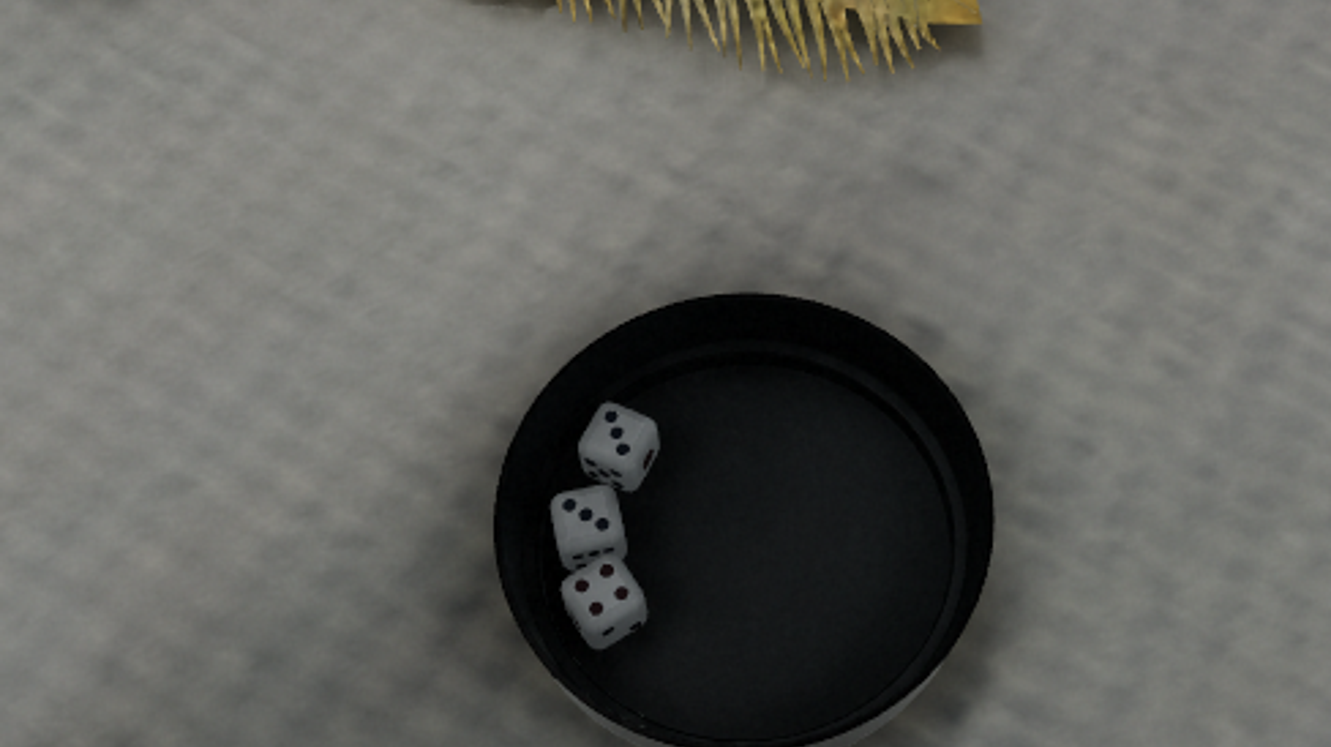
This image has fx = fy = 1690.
**Question:** Need depth of the white die located at (623, 462) from the camera.
[A] 158 mm
[B] 48 mm
[C] 287 mm
[D] 87 mm
**Answer:** C

**Question:** need width of the die located at (601, 620)
**Answer:** 11 mm

**Question:** What distance separates the die located at (601, 620) from the camera?
[A] 148 mm
[B] 502 mm
[C] 273 mm
[D] 81 mm
**Answer:** C

**Question:** How far apart, point to point, are the die located at (601, 620) and the white die located at (623, 462)?
[A] 280 mm
[B] 61 mm
[C] 28 mm
[D] 130 mm
**Answer:** C

